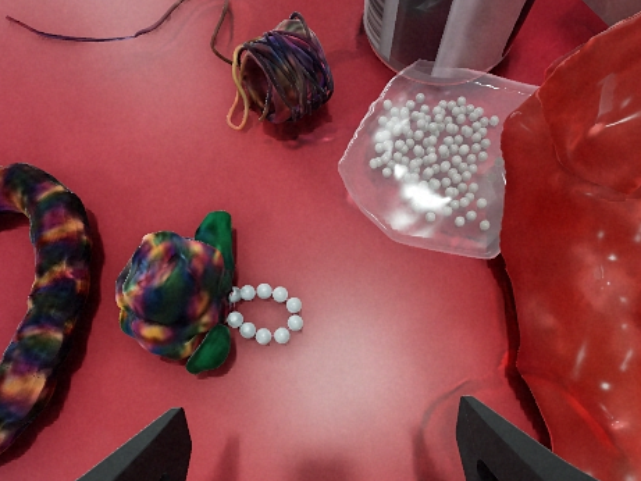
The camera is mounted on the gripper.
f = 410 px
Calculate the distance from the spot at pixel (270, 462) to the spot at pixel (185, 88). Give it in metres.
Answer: They're about 0.197 m apart.
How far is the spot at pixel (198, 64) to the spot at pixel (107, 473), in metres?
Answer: I get 0.225 m.
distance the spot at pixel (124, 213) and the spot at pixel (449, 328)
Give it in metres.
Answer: Best guess: 0.165 m.
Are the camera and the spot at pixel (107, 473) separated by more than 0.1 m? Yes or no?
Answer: no
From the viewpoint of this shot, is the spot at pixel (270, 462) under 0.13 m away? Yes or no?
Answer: no
